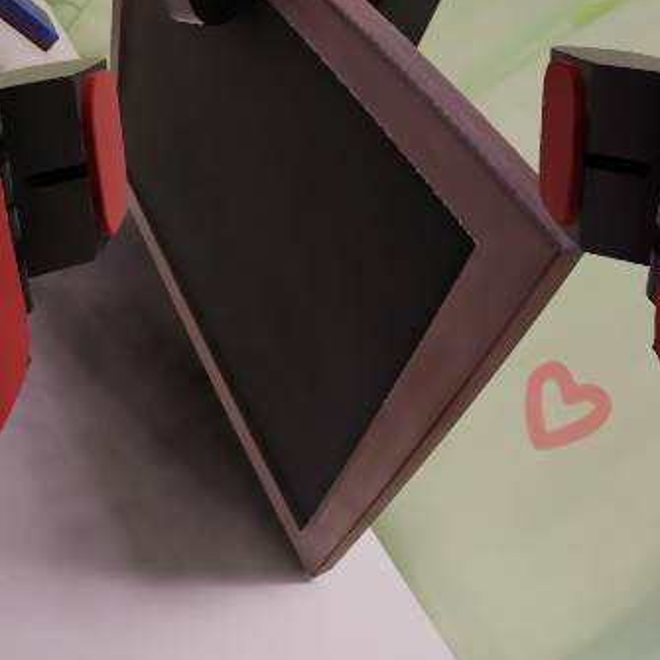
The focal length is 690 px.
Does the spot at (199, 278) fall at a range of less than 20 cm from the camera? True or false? False
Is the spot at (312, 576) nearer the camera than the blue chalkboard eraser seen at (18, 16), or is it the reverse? The closer one is the spot at (312, 576).
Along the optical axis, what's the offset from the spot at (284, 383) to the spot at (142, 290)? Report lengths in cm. Close to 9.4 cm.
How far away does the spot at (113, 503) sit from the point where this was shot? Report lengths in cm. 28.1 cm, roughly.
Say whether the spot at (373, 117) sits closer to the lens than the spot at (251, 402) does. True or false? True
